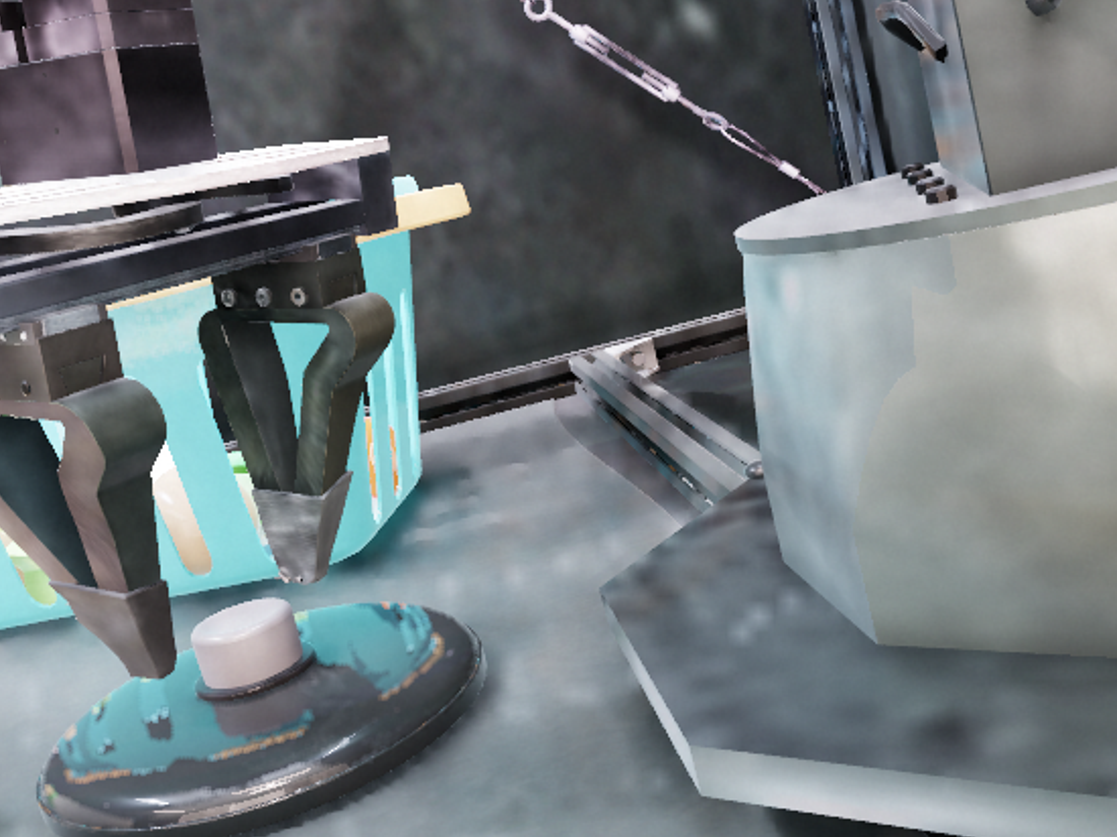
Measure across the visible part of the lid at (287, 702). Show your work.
Real span ~ 11.1 cm
Edges: (36, 787), (479, 639)
Span in pixels = sqrt((479 - 36)**2 + (787 - 639)**2) = 467 px
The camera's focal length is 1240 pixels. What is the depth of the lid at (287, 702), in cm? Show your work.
Distance from the camera = focal length * real span / span in pixels = 1240 * 11.1 / 467 = 29.5 cm
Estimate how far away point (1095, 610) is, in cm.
19.3
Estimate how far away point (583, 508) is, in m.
0.446
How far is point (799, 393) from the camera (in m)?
0.226
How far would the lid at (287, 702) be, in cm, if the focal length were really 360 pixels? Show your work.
Distance from the camera = focal length * real span / span in pixels = 360 * 11.1 / 467 = 8.6 cm
